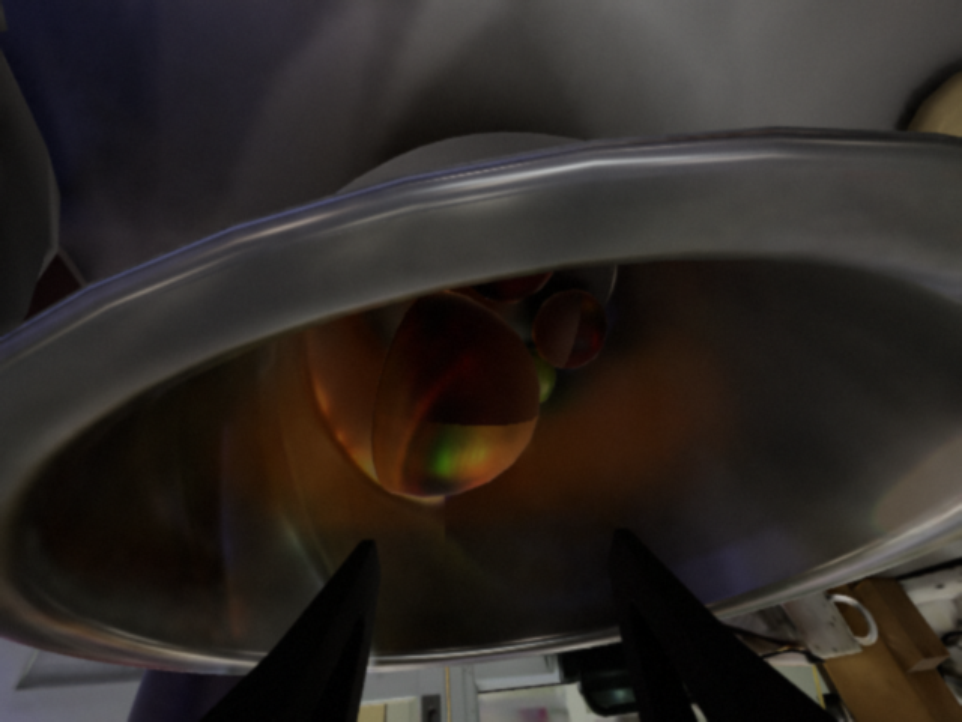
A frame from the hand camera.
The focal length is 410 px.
sensor-to-small reddish-brown fruit at <577, 316> distance:
139 millimeters
the small reddish-brown fruit at <577, 316> physical width:
28 millimeters
